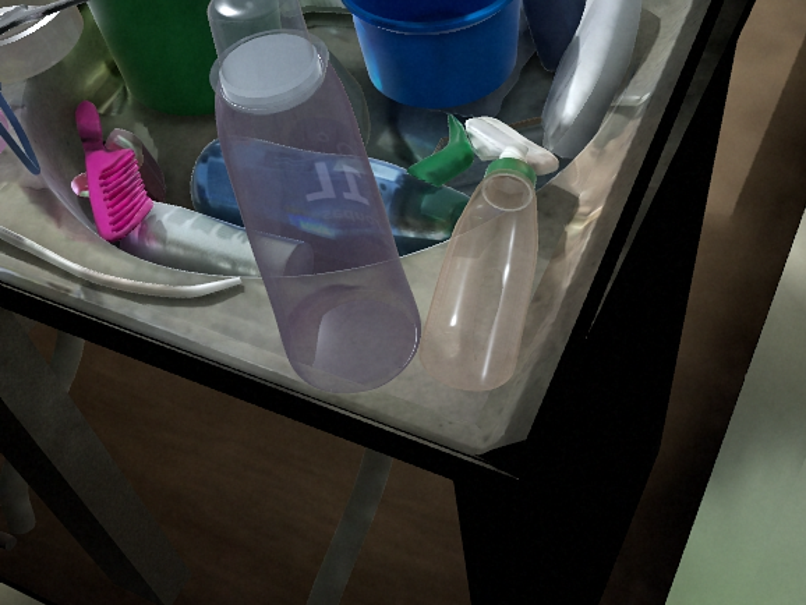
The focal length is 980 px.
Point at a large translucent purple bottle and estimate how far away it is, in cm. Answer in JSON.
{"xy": [286, 169], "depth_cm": 48.3}
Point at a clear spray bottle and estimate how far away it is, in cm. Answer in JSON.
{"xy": [505, 225], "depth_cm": 62.9}
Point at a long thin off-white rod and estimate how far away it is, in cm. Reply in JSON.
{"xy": [55, 258], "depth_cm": 70.3}
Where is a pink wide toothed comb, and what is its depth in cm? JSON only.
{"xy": [127, 205], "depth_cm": 77.4}
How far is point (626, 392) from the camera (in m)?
0.96
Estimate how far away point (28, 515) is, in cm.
146.6
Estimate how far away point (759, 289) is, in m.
1.68
